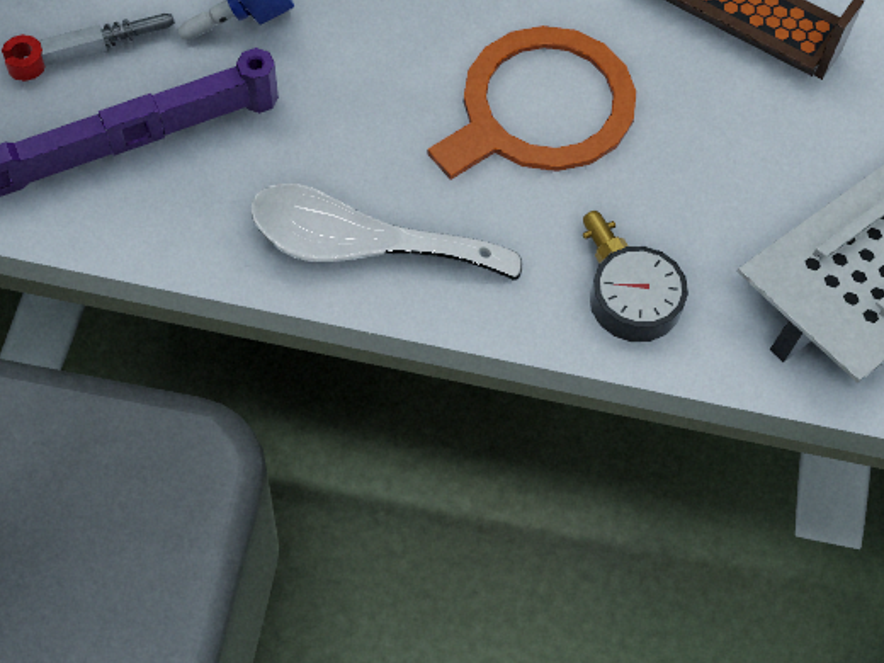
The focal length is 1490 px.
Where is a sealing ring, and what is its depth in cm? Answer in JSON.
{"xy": [468, 147], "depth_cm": 75.8}
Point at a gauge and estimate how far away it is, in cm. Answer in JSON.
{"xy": [641, 294], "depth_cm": 70.6}
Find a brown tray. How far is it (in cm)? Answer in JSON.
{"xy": [784, 19], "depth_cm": 78.1}
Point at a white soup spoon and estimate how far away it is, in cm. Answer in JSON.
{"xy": [310, 238], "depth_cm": 73.7}
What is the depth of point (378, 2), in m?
0.807
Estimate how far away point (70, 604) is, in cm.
102.4
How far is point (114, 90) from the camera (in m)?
0.782
